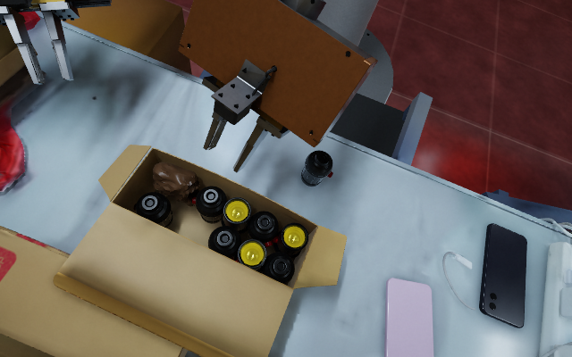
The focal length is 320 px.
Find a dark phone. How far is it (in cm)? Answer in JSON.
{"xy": [493, 296], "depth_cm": 45.9}
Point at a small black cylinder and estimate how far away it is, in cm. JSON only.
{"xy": [318, 170], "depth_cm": 43.8}
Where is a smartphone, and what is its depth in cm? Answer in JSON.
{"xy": [417, 340], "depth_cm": 41.9}
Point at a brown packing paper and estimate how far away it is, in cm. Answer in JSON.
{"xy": [181, 185], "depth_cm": 37.6}
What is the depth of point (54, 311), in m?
0.297
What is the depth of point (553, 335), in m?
0.437
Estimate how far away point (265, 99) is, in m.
0.278
